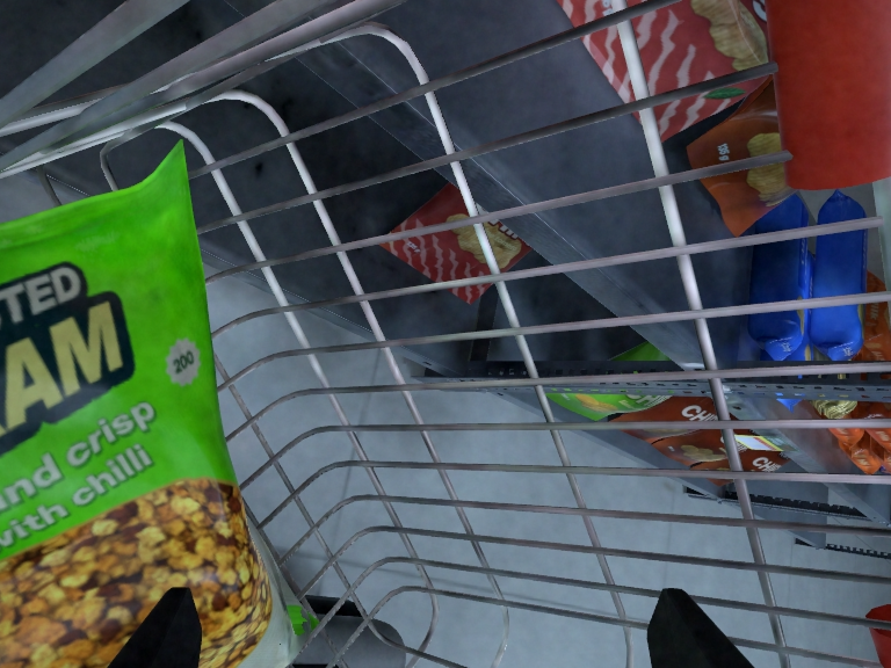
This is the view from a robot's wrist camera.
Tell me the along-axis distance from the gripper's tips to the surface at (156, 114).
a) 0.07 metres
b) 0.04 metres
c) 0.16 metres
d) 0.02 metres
c
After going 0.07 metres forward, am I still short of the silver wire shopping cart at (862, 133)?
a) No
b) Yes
b
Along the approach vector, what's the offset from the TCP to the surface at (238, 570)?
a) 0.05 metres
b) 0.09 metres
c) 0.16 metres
b
